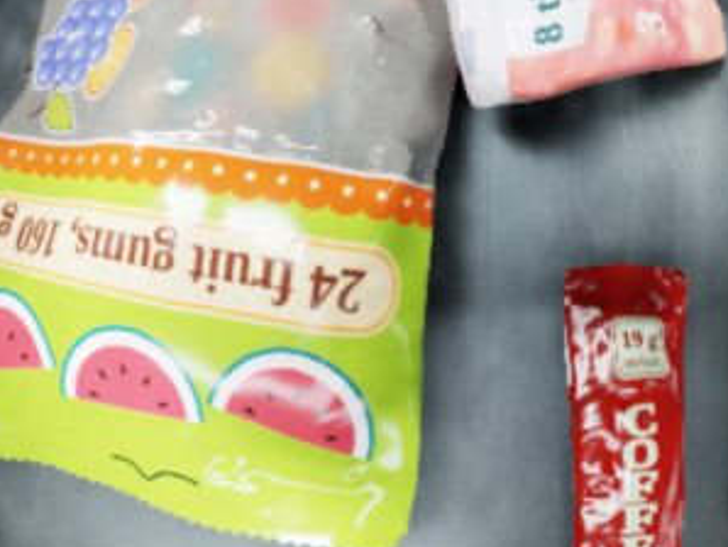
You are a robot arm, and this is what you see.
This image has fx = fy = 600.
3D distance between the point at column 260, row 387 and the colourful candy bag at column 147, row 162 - 5.2 centimetres
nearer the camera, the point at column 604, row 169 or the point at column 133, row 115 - The point at column 133, row 115
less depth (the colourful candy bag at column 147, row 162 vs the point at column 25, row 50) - The colourful candy bag at column 147, row 162
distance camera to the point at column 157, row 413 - 12.7 centimetres
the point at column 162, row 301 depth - 12.2 centimetres
